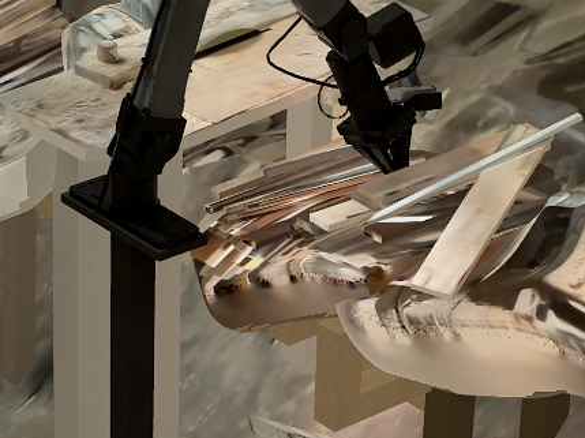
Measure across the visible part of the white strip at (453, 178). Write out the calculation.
True size ≈ 33.9 cm
Edges: (358, 226), (580, 115)
Apparent size = √((580 − 358)² + (226 − 115)²) = 248 px
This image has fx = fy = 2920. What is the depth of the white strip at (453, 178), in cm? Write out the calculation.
Distance from the camera = focal length × true size ÷ apparent size = 2920 × 33.9 ÷ 248 = 399.1 cm
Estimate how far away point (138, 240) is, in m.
3.758
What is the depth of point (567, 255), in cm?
371.7
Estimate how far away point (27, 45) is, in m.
4.736
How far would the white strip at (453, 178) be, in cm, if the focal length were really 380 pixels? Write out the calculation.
Distance from the camera = focal length × true size ÷ apparent size = 380 × 33.9 ÷ 248 = 51.9 cm
